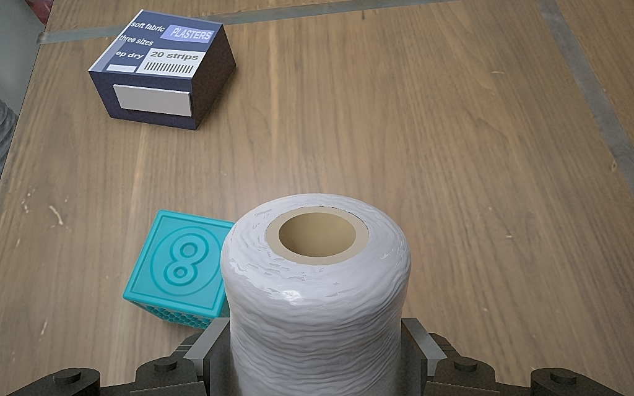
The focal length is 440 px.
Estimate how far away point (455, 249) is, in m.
0.287
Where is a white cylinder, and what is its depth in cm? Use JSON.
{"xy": [311, 249], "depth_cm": 12.3}
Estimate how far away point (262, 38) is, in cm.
39.2
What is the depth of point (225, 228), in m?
0.247
